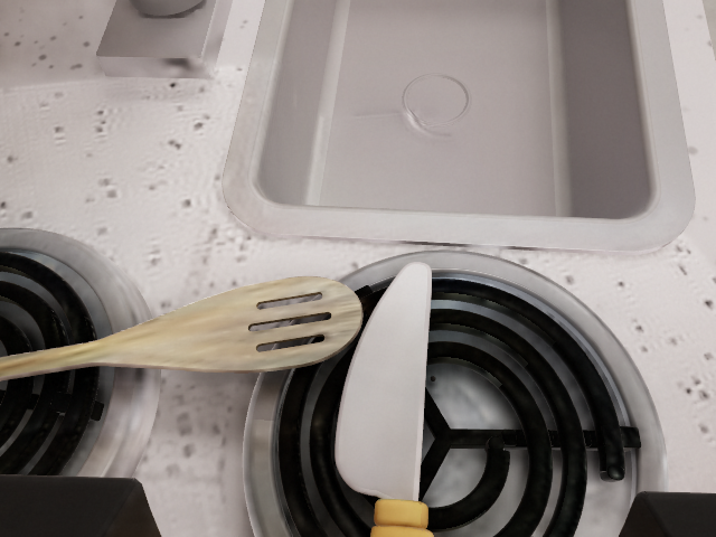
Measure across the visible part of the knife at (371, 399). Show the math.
Real size ~ 2.5 cm
Opposite edges: (341, 400), (424, 399)
Size in the image = sqrt((424 - 341)**2 + (400 - 399)**2) = 83 px
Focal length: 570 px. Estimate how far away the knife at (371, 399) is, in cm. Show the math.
Depth = focal length * real size / size in the image = 570 * 2.5 / 83 = 17.2 cm
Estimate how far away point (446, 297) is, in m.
0.193
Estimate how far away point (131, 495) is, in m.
0.047
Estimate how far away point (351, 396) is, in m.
0.174
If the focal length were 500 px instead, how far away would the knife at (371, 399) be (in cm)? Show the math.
Depth = focal length * real size / size in the image = 500 * 2.5 / 83 = 15.1 cm
